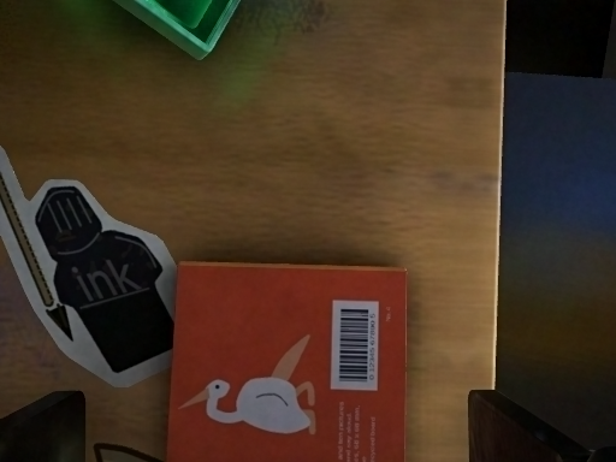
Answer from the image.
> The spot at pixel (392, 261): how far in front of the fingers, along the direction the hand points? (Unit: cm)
about 3.4 cm
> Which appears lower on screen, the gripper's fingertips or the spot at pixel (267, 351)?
the gripper's fingertips
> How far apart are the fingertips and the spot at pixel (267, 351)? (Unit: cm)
about 2.2 cm
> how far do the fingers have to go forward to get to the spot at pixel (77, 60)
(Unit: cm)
about 3.4 cm
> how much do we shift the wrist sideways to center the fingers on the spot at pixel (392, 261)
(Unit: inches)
right: 1.4 in
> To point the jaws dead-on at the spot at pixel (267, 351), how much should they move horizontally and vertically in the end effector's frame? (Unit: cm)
left: 0.5 cm; up: 1.1 cm
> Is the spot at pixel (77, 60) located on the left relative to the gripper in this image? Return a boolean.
true
